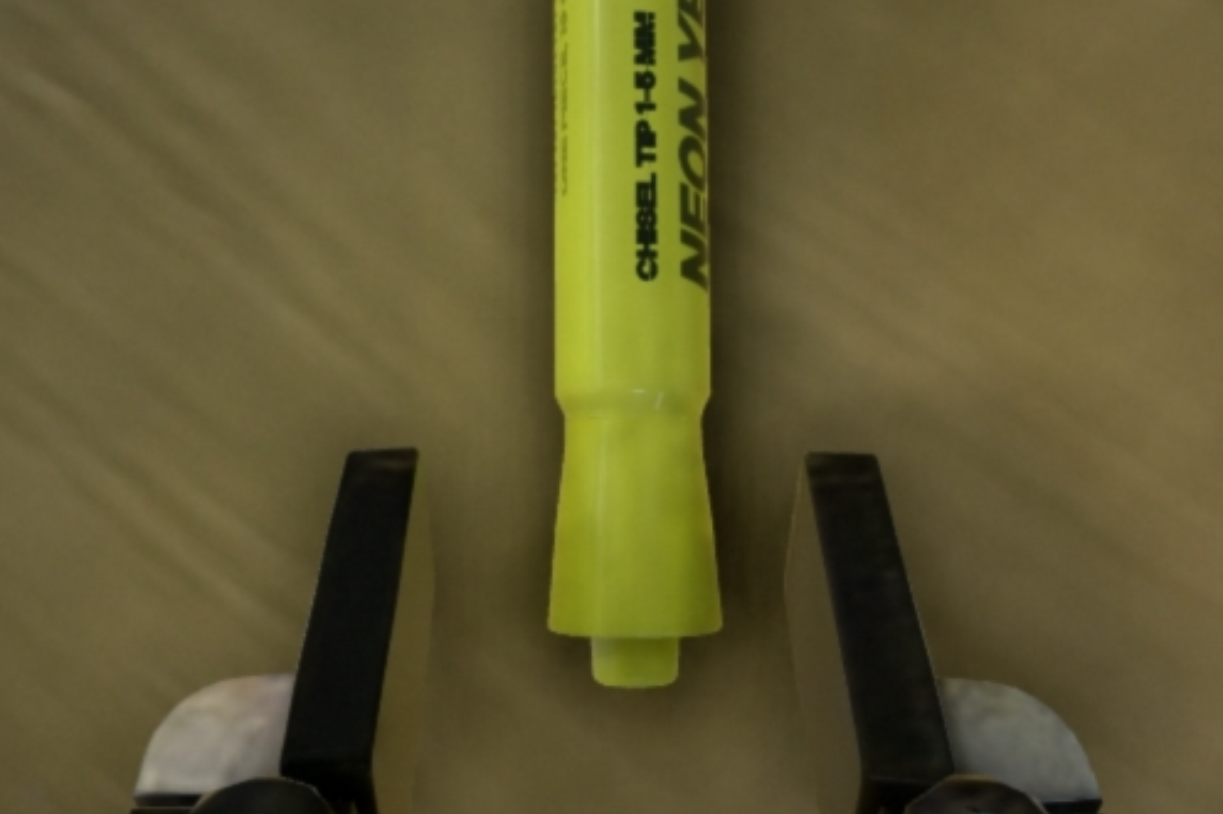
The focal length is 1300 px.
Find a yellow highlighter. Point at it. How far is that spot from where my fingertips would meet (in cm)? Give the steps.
Where the fingertips would meet: pixel (610, 504), depth ≈ 13.6 cm
Yellow highlighter: pixel (607, 312), depth ≈ 13.5 cm
Forward = object depth − fingertip depth = 13.5 − 13.6 = -0.1 cm
Right of the fingertips ≈ 0.0 cm
Down from the fingertips ≈ -2.0 cm
Straight-line distance = √(forward² + right² + down²) = √((-0.1)² + 0.0² + (-2.0)²) = 2.0 cm
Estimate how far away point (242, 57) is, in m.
0.157
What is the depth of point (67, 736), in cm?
15.0
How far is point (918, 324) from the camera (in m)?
0.153
